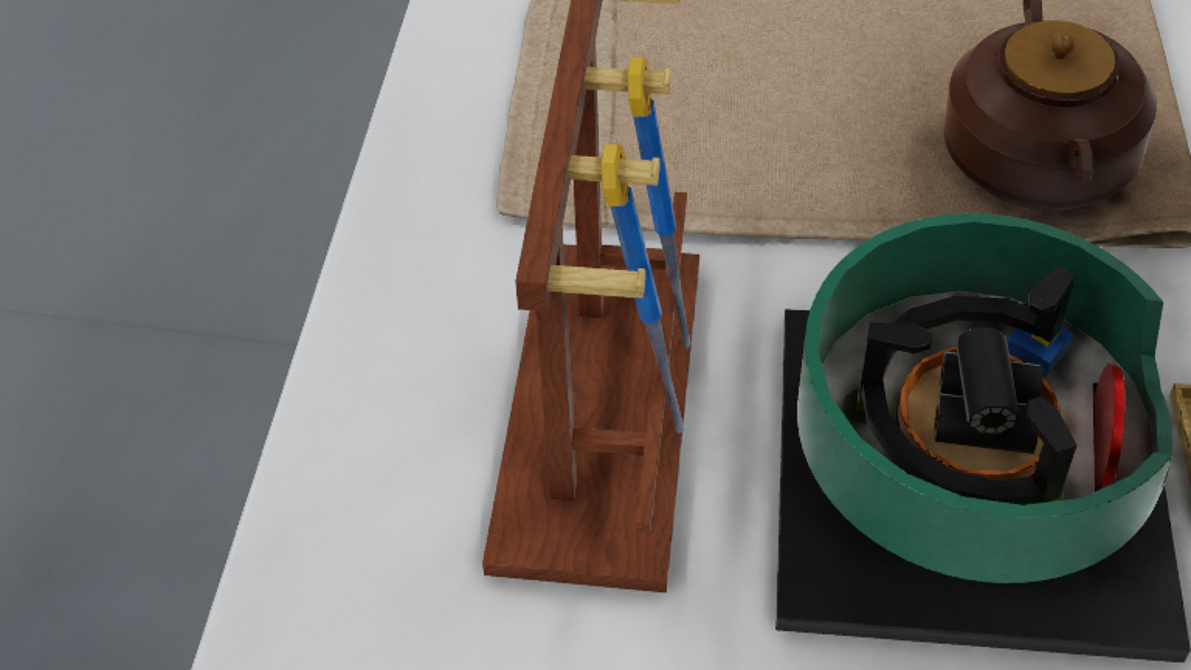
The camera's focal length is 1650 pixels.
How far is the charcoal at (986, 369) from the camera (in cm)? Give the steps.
True size ~ 5.1 cm
Opposite edges: (980, 327), (995, 433)
Size in the image = sqrt((995 - 980)**2 + (433 - 327)**2) = 107 px
Distance from the camera = focal length * true size / size in the image = 1650 * 5.1 / 107 = 78.6 cm
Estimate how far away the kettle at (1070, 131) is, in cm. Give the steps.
True size ~ 11.8 cm
Opposite edges: (967, 51), (1132, 179)
Size in the image = sqrt((1132 - 967)**2 + (179 - 51)**2) = 209 px
Distance from the camera = focal length * true size / size in the image = 1650 * 11.8 / 209 = 93.2 cm
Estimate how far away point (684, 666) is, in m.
0.778
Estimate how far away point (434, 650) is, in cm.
78.7
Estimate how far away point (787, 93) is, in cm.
102.5
